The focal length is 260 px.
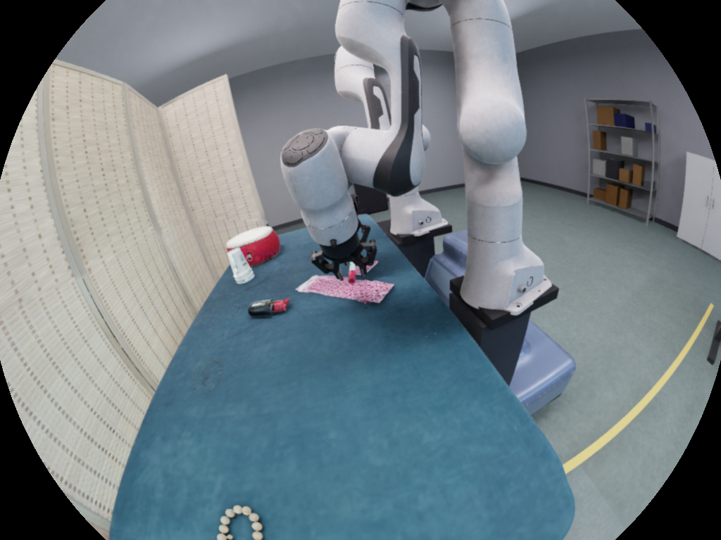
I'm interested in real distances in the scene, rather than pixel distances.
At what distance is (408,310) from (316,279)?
32.5 cm

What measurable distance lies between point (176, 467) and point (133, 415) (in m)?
0.32

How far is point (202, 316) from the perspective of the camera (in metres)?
0.69

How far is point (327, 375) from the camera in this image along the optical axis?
1.397 feet

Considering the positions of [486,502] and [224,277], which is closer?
[486,502]

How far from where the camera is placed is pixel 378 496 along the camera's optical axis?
0.22 meters

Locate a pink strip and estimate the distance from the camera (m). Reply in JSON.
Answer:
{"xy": [348, 287], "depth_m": 0.682}

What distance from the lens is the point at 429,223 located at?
2.950 feet

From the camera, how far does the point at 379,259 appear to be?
2.639 feet

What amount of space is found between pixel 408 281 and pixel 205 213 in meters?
1.27

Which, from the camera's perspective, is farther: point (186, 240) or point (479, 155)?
point (186, 240)

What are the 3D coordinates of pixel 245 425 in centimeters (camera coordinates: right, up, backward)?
(-19.1, -25.8, -34.2)

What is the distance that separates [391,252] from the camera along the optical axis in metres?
0.84

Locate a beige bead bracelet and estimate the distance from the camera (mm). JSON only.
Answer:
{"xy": [238, 508], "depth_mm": 200}

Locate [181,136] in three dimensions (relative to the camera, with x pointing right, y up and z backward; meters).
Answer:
(-1.014, 0.755, -1.062)

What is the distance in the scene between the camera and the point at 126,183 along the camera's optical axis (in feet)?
2.03

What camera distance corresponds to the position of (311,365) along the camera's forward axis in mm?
454

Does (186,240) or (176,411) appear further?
(186,240)

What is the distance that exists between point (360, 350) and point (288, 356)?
0.490ft
